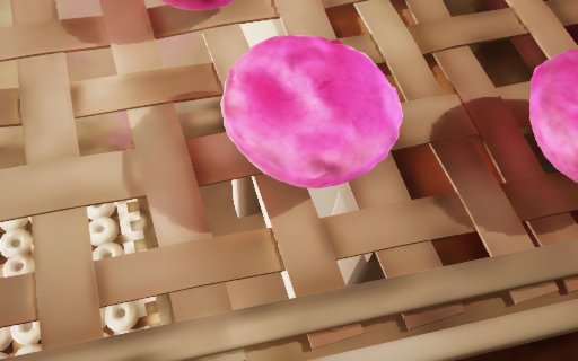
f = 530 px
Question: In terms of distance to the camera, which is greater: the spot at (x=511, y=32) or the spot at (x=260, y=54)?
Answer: the spot at (x=511, y=32)

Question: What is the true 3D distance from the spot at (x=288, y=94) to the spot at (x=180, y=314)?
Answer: approximately 3.1 inches

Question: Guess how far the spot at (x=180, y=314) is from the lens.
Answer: approximately 6.4 inches

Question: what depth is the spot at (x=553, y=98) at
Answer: approximately 7.0 inches

